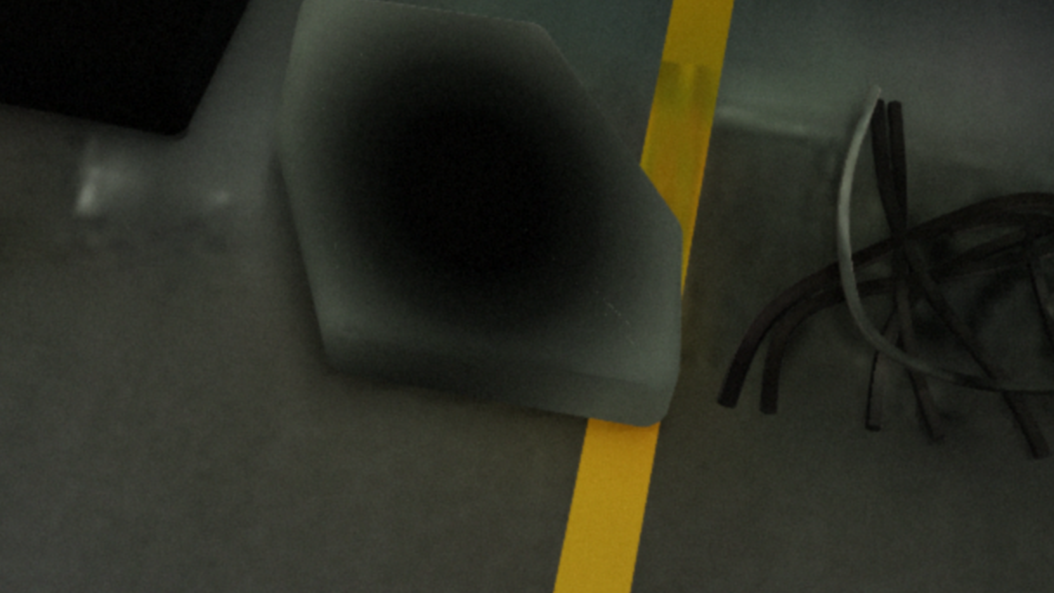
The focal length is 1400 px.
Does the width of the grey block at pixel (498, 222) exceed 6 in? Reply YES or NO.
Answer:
YES
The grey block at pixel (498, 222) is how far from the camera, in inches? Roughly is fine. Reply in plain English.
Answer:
It's 30 in away.
